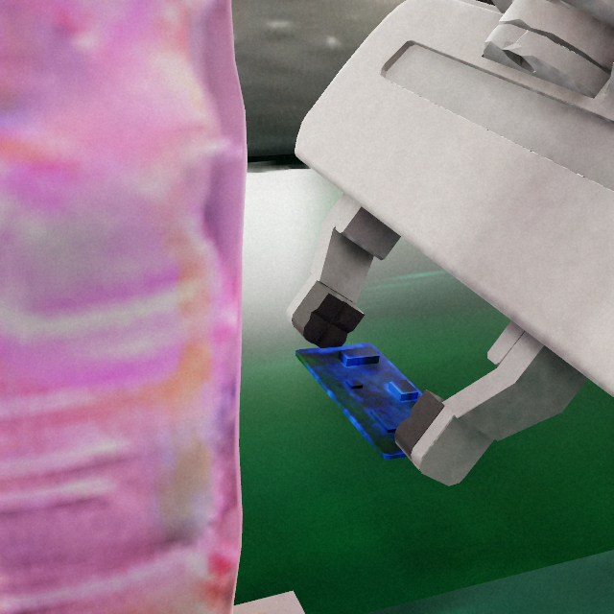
Operator: Please report the distance between the lens and point column 64, row 24. In m, please.
Robot: 0.128
Operator: I want to know how far point column 85, row 359 is from the camera. In m, please.
Robot: 0.151
Operator: Next: depth of point column 591, row 210 minus depth of point column 26, row 7. In m, please.
Robot: 0.100
